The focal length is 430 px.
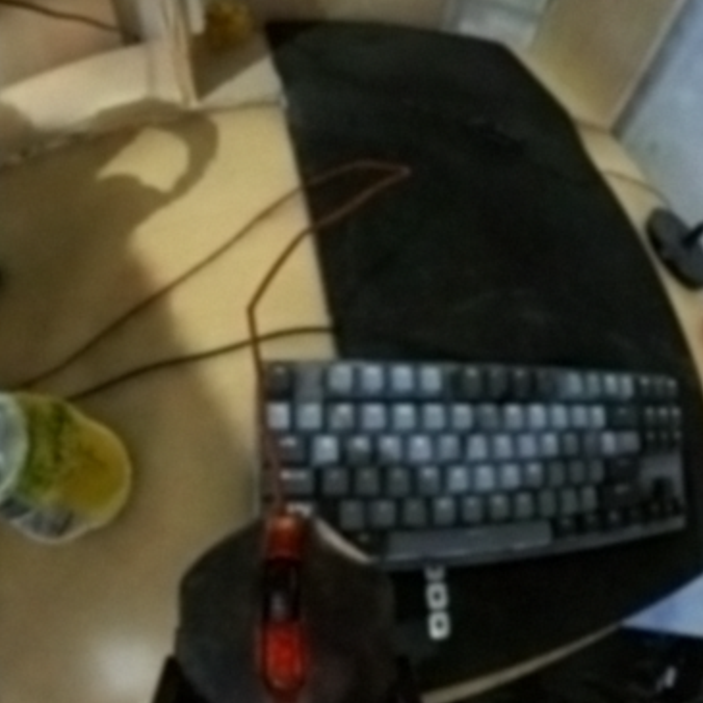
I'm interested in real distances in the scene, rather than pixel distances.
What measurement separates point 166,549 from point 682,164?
3.614ft

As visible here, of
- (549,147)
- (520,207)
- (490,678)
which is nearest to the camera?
(490,678)

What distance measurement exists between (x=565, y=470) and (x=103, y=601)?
328 millimetres

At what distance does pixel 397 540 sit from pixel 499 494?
75 millimetres

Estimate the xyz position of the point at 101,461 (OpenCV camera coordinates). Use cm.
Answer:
(-13.4, 5.7, 19.5)

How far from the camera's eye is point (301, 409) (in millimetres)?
247

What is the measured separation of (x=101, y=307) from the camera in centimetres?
29.7

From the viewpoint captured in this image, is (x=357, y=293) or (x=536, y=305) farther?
(x=536, y=305)

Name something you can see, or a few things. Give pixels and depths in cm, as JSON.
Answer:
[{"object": "yellow can", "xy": [81, 465], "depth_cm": 18.2}, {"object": "red mouse cable", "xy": [260, 289], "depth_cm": 18.0}, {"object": "black computer mouse", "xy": [276, 650], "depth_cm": 8.7}, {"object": "black gooseneck desk lamp", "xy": [684, 247], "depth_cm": 42.7}]

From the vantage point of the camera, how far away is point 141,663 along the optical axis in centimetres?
19.5

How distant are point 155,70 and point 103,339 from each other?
0.395 m

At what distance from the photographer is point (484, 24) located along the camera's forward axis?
0.610 meters

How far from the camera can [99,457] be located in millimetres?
194

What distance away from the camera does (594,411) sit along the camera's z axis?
27.8cm

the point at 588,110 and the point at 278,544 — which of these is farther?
the point at 588,110

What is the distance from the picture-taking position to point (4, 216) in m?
0.327

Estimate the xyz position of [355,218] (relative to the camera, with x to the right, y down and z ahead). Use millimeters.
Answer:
(6, -116, 361)

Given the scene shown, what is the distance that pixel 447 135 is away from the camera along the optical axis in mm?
439
